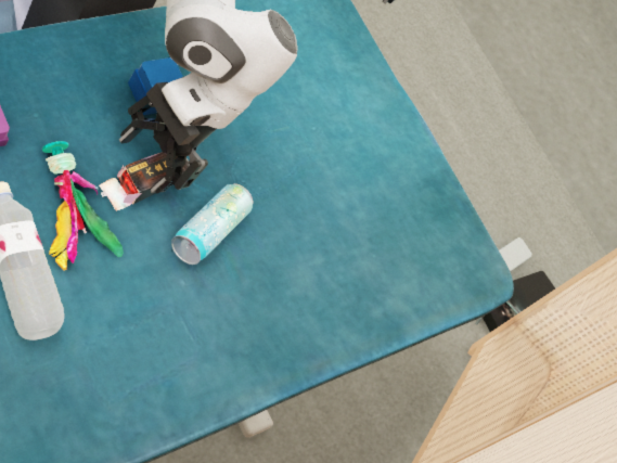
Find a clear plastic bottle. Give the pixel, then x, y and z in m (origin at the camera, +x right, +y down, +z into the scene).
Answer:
(15, 261), at (-0.399, 0.041, 1.494)

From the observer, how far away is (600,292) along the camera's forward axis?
2285 mm

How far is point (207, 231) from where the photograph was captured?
5.447 feet

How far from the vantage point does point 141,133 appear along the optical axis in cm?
175.8

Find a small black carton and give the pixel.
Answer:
[142, 167]

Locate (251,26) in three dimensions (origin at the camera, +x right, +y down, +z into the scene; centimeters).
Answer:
(-7.8, -27.7, 148.1)

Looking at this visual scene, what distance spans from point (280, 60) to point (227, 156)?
1.132ft

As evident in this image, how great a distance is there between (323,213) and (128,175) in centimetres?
35.3

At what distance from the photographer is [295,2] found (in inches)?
80.77

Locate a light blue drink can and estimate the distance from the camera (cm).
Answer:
(231, 209), 169.9 cm

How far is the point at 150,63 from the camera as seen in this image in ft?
5.756

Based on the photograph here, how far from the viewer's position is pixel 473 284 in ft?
6.321

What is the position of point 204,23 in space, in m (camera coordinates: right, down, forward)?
(-0.138, -0.276, 1.452)

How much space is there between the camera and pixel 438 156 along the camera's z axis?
203.3cm

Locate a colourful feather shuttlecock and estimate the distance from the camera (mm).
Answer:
(68, 238), 1601 mm

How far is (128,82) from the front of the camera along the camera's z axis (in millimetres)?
1790

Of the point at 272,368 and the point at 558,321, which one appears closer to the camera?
the point at 272,368

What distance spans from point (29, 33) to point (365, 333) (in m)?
0.723

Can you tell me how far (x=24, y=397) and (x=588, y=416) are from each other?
2.589 feet

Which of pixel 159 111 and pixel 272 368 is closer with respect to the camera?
pixel 159 111

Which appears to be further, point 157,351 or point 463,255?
point 463,255
